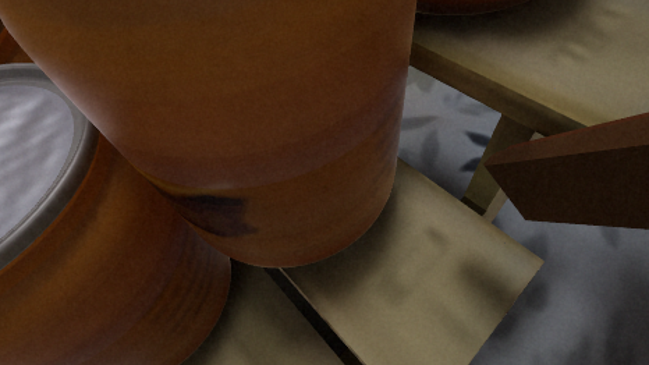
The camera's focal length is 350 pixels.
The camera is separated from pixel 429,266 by ten centimetres.
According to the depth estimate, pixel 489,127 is twenty-two centimetres from the camera.
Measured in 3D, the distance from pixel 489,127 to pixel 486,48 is sixteen centimetres.
